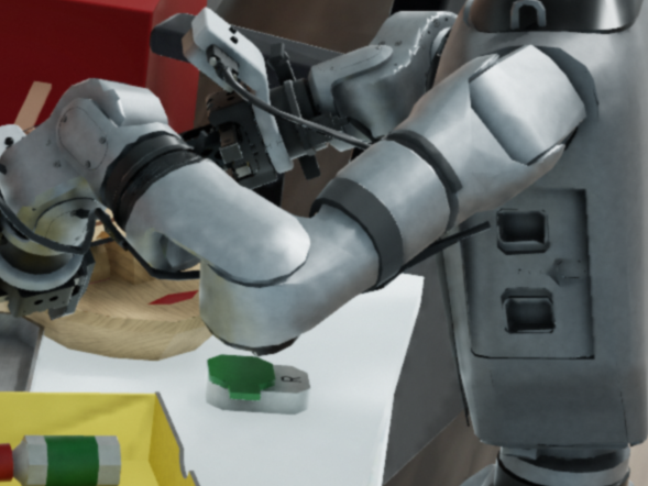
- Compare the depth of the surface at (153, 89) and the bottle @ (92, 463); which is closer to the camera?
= bottle @ (92, 463)
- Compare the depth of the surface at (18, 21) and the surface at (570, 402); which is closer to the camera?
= surface at (570, 402)
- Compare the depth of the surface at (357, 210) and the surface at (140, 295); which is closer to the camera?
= surface at (357, 210)
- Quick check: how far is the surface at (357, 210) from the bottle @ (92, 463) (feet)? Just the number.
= 1.0
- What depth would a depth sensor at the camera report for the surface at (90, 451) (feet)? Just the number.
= 7.8
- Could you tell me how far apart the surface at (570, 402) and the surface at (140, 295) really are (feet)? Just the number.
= 1.1
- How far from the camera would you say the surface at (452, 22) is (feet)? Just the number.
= 8.5
